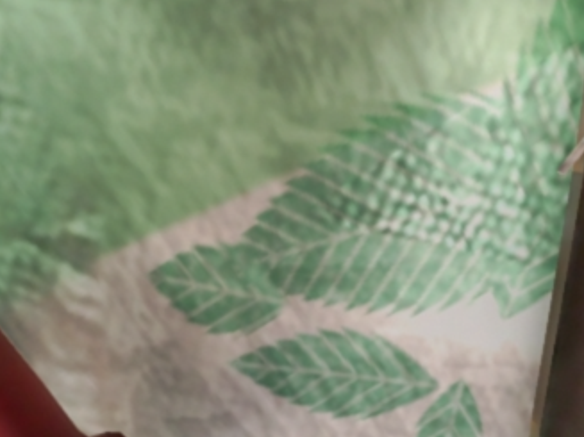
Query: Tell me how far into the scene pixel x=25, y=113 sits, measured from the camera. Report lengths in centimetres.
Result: 11.6 cm
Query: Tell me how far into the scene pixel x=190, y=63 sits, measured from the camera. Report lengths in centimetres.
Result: 11.4 cm
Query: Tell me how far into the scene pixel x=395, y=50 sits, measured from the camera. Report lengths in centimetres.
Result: 11.2 cm
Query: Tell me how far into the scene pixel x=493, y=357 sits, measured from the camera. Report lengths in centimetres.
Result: 12.7 cm
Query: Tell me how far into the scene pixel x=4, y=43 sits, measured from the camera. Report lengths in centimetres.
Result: 11.4 cm
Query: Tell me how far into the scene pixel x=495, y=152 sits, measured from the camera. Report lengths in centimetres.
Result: 11.6 cm
